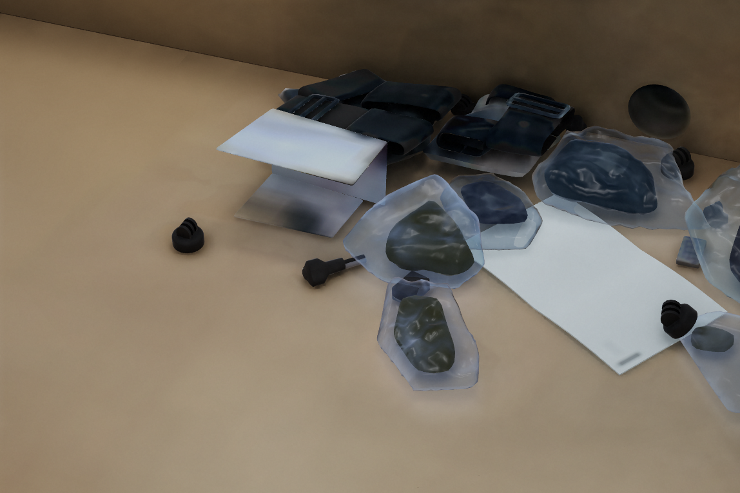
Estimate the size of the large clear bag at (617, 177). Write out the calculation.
Real span ≈ 12.2 cm
Opposite edges: (542, 161), (690, 194)
Apparent span = √((690 − 542)² + (194 − 161)²) = 152 px
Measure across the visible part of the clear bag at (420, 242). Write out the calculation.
Real span ≈ 9.4 cm
Opposite edges: (380, 279), (465, 203)
Apparent span = √((465 − 380)² + (279 − 203)²) = 114 px
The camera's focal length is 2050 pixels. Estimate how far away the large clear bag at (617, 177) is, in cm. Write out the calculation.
Depth = focal length × real span ÷ apparent span = 2050 × 12.2 ÷ 152 = 164.5 cm
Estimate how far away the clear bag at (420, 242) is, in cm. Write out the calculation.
Depth = focal length × real span ÷ apparent span = 2050 × 9.4 ÷ 114 = 169.0 cm
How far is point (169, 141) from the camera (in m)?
1.752
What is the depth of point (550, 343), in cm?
153.4
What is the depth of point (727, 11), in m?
1.628
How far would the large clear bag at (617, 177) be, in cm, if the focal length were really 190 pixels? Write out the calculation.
Depth = focal length × real span ÷ apparent span = 190 × 12.2 ÷ 152 = 15.2 cm
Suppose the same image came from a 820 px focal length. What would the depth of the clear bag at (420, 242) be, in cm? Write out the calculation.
Depth = focal length × real span ÷ apparent span = 820 × 9.4 ÷ 114 = 67.6 cm
